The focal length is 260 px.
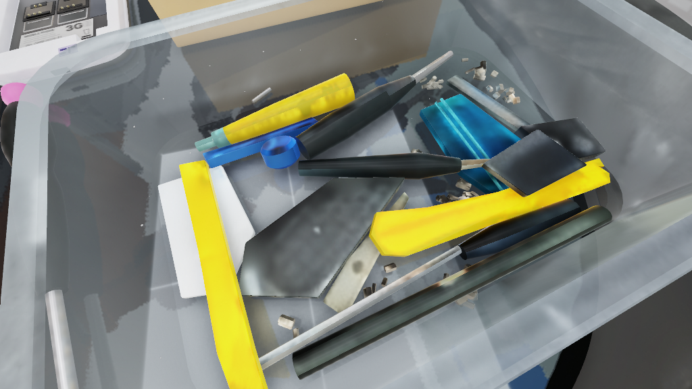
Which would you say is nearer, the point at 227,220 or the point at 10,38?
the point at 227,220

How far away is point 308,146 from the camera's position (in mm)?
94

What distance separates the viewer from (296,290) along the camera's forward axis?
0.078 meters

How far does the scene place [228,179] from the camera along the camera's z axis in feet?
0.326

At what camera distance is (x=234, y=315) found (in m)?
0.071

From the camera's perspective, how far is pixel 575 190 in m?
0.089

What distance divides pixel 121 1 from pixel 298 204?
166mm

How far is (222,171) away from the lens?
0.325 ft

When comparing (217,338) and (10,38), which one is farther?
(10,38)

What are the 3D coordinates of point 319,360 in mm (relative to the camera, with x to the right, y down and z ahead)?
(-7, 43, 68)

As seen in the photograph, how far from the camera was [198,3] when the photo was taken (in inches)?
4.84

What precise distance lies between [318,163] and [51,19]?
0.586 ft

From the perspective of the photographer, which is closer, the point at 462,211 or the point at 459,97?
the point at 462,211

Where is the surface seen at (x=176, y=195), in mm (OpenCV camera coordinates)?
(-62, 0, 95)

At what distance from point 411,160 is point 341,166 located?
25 millimetres

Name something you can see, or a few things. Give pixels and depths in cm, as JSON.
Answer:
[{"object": "yellow tube", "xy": [286, 114], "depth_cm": 10.3}, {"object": "black handled screwdriver", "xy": [375, 166], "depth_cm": 9.3}, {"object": "long dark bar", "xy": [576, 227], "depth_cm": 7.8}, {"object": "yellow flat strip", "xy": [209, 233], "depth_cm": 8.3}, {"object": "long screwdriver", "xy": [496, 240], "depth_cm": 8.0}]

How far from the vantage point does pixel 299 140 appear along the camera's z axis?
94mm

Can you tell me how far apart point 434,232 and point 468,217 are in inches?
0.50
